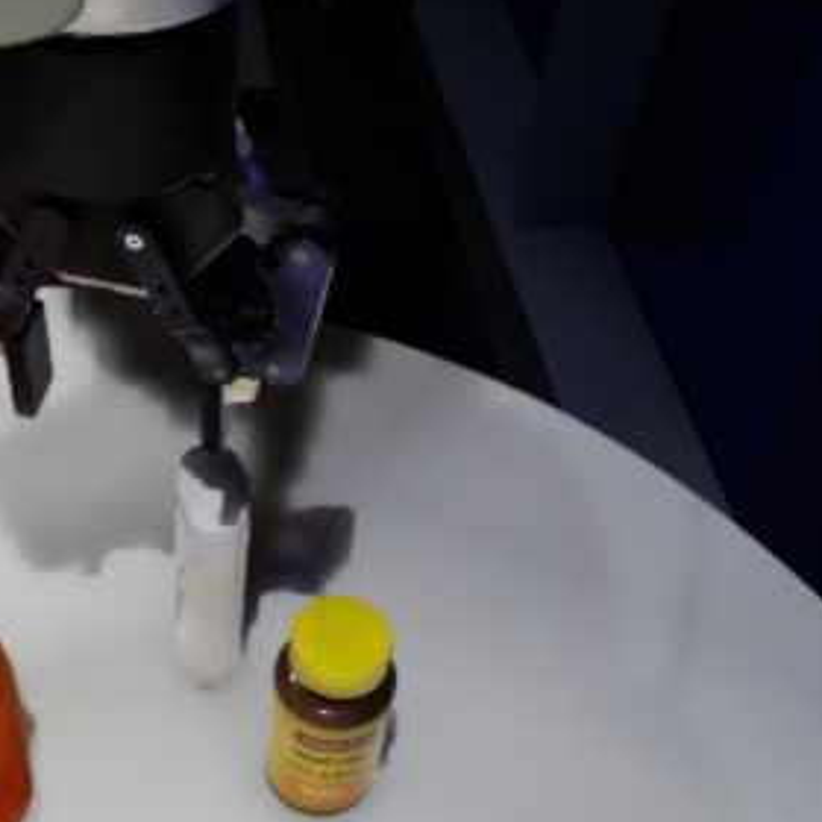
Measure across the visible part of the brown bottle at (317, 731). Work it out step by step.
True span ~ 4.7 cm
Endpoints: (270, 723), (381, 742)
Span in pixels = sqrt((381 - 270)**2 + (742 - 723)**2) = 113 px
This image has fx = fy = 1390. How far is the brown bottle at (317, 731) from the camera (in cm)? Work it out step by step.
Distance = focal length * true span / span in pixels = 1390 * 4.7 / 113 = 57.8 cm
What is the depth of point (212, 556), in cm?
56.9
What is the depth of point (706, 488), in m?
2.219
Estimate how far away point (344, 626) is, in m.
0.544
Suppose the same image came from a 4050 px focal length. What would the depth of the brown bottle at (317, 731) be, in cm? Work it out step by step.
Distance = focal length * true span / span in pixels = 4050 * 4.7 / 113 = 168.5 cm
